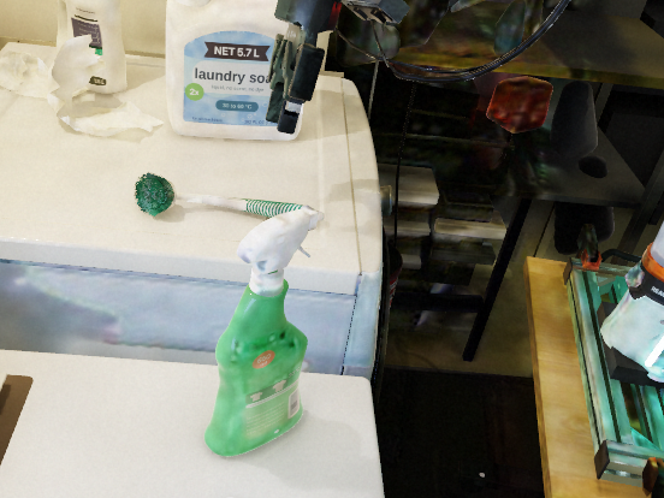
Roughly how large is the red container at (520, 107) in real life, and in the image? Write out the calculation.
Real size ≈ 14.2 cm
Edges: (511, 132), (527, 76)
Size in the image = sqrt((527 - 511)^2 + (132 - 76)^2) = 58 px
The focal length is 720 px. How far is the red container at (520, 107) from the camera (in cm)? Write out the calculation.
Depth = focal length * real size / size in the image = 720 * 14.2 / 58 = 176.3 cm
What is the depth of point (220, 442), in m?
0.760
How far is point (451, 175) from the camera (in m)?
2.065
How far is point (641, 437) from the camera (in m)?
1.012
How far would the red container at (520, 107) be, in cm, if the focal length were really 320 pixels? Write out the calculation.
Depth = focal length * real size / size in the image = 320 * 14.2 / 58 = 78.3 cm
